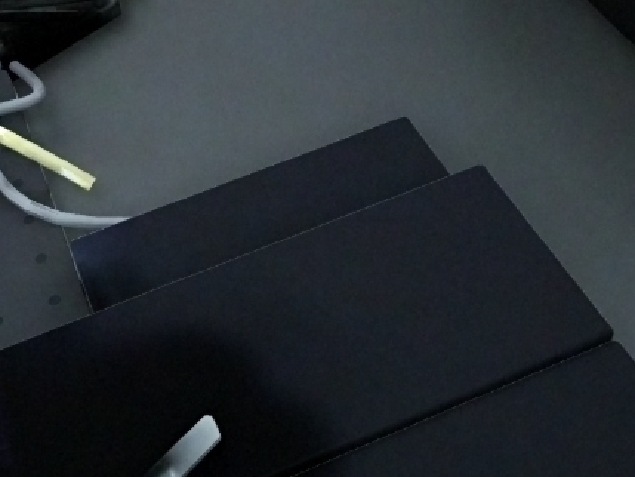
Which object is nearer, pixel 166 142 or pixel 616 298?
pixel 616 298

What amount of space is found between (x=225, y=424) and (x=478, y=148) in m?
0.21

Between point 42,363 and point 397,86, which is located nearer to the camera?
point 42,363

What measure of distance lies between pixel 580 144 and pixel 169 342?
22.7 cm

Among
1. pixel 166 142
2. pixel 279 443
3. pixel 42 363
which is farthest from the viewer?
pixel 166 142

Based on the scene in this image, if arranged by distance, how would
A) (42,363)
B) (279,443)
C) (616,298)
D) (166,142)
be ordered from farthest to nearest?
(166,142) → (616,298) → (42,363) → (279,443)

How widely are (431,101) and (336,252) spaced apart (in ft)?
0.52

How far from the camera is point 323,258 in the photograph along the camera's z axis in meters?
0.35

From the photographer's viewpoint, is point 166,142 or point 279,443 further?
point 166,142

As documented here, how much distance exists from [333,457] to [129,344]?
0.08 m

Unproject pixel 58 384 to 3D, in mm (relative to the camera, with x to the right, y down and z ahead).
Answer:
(-88, 49, 328)

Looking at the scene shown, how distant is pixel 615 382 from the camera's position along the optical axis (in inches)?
12.39

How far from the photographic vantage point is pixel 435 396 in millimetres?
314

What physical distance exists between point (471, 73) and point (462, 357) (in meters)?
0.21

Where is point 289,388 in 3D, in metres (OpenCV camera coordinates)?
(-0.009, 0.049, 0.320)

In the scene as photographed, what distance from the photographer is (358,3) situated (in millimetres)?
541

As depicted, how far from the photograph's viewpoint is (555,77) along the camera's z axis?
0.49 m

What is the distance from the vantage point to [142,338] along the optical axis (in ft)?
1.11

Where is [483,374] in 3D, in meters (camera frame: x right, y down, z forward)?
(0.053, 0.044, 0.318)

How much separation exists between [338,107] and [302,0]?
0.293 feet

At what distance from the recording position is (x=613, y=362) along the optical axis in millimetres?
320

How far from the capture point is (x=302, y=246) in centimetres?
35.8

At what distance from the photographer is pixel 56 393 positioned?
32.5 cm
